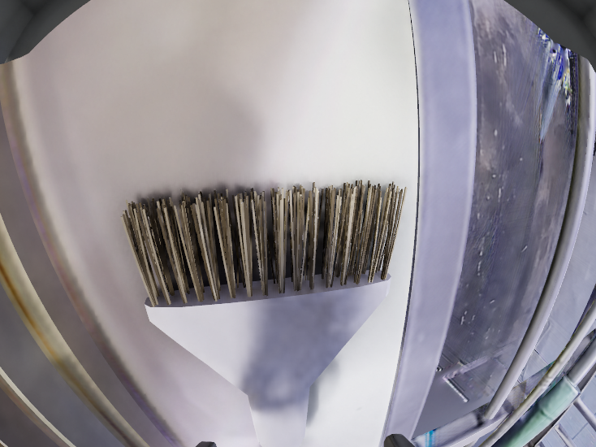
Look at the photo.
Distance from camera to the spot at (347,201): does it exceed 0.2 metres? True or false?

false

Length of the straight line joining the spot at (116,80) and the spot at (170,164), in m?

0.027 metres

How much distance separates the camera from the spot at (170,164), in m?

0.072 metres

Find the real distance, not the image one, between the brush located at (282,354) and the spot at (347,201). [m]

0.050 metres

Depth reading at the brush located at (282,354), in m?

0.088 metres

